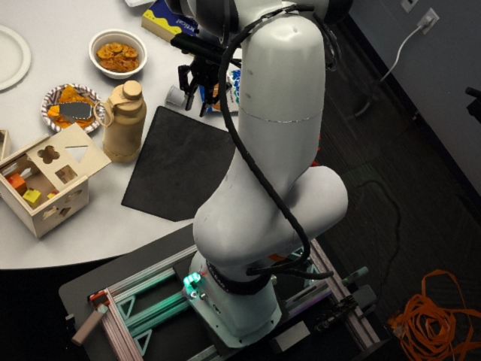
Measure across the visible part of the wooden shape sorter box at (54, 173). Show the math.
Real size ≈ 23.1 cm
Opposite edges: (9, 206), (96, 144)
Apparent size = √((96 − 9)² + (206 − 144)²) = 107 px
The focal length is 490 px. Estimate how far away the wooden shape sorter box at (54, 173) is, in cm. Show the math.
Depth = focal length × real size / apparent size = 490 × 23.1 / 107 = 105.8 cm
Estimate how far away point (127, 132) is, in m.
1.104
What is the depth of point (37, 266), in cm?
108.2
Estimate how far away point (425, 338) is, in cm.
205.9
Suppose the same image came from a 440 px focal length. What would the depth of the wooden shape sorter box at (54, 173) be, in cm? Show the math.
Depth = focal length × real size / apparent size = 440 × 23.1 / 107 = 95.0 cm
